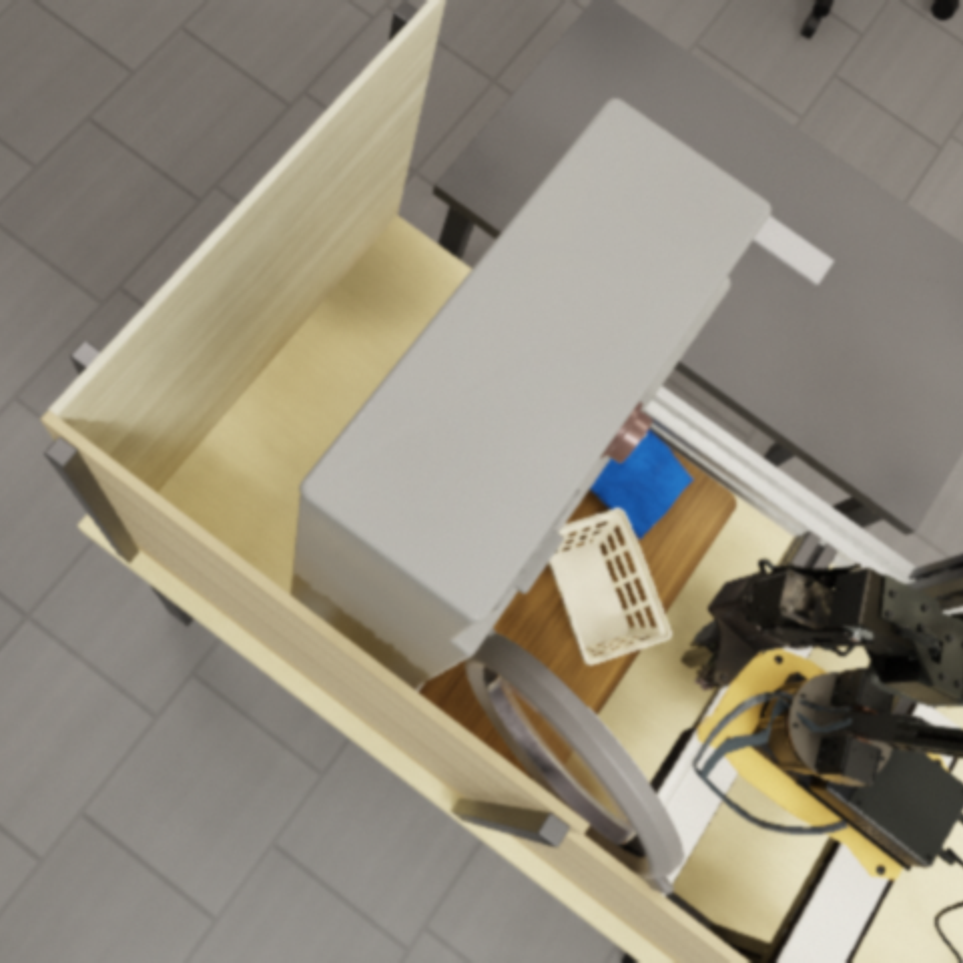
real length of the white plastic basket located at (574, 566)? about 14.6 cm
